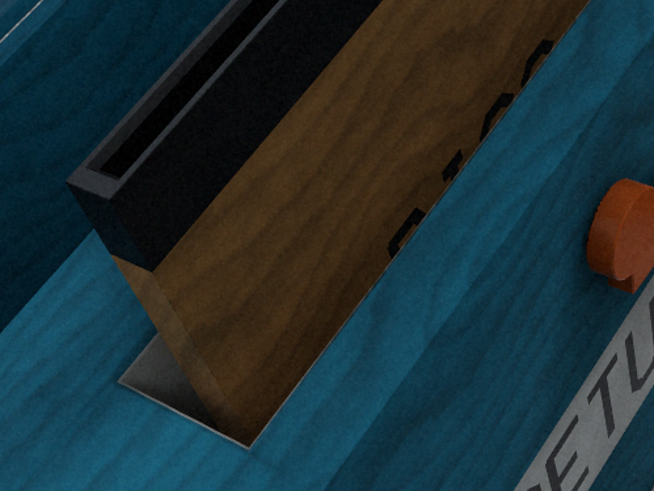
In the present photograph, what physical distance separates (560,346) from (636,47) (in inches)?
1.96

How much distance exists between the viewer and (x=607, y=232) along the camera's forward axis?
204 millimetres

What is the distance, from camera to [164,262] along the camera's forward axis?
167mm

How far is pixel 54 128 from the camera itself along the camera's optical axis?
0.26m

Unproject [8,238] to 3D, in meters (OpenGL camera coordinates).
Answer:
(-0.061, 0.001, -0.255)

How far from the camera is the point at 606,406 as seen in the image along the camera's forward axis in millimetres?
244

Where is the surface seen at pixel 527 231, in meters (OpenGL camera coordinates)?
(0.029, 0.002, -0.191)

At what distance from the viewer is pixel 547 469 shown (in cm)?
23.0

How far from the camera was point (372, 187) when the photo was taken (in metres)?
0.20

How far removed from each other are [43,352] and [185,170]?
0.05 m

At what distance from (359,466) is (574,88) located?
0.07 meters

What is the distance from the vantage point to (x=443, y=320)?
0.18 m

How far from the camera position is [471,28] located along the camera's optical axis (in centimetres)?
20.9

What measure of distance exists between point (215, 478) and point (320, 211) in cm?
4.3

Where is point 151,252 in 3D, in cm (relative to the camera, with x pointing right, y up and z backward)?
(-2.2, -0.1, -16.4)

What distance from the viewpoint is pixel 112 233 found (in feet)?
0.54
